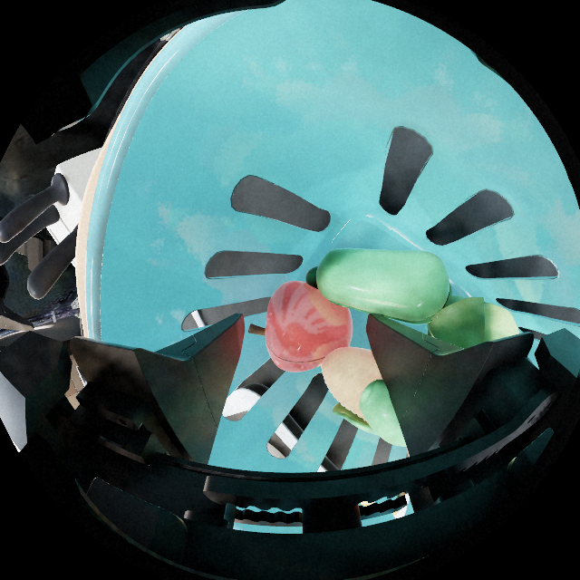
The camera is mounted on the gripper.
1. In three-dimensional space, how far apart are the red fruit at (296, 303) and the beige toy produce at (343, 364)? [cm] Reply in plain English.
Measured in 3D, the distance from the red fruit at (296, 303) to the beige toy produce at (343, 364) is 3.9cm.
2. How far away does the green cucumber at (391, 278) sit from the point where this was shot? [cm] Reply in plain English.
Relative to the camera, the green cucumber at (391, 278) sits at a depth of 9.7cm.
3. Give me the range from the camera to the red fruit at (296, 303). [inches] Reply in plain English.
Relative to the camera, the red fruit at (296, 303) sits at a depth of 4.5in.
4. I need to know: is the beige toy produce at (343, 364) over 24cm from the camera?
no
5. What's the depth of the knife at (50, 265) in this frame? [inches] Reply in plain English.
The distance between the lens and the knife at (50, 265) is 2.2in.
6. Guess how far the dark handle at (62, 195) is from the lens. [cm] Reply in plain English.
The dark handle at (62, 195) lies at roughly 6.5cm from the camera.
